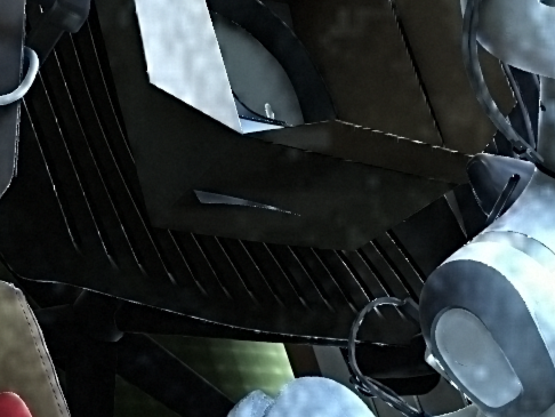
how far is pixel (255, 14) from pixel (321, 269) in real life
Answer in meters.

0.27 m.

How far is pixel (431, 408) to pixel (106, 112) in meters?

0.45 m.

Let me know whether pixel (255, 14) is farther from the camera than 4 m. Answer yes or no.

No.

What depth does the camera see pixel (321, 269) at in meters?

1.72 m.

